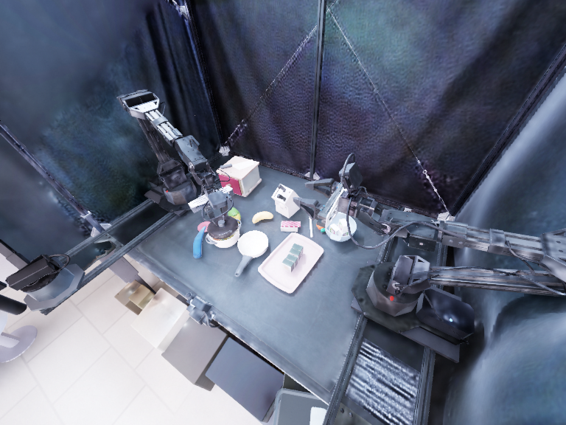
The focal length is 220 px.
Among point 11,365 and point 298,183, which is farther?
point 11,365

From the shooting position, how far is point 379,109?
2.490ft

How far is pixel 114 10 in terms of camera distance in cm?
71.5

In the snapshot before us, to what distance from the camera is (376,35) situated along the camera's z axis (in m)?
0.642

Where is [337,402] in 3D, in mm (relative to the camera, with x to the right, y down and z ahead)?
(123, 430, 490)

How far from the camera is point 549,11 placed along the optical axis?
0.469 metres

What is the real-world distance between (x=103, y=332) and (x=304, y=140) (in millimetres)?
1669

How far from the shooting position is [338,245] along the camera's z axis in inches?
32.16

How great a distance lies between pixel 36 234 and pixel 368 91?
4.223 ft

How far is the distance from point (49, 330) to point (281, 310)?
170.9 centimetres

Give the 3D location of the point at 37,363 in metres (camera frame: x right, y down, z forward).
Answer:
(-1.414, 0.870, 1.247)

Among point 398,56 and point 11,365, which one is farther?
point 11,365

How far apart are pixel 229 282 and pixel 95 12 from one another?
961mm

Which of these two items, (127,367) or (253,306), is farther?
(127,367)

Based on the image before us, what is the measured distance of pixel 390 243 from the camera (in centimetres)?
78.9

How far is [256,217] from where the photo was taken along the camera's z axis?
89.8cm

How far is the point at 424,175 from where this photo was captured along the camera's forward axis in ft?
2.679
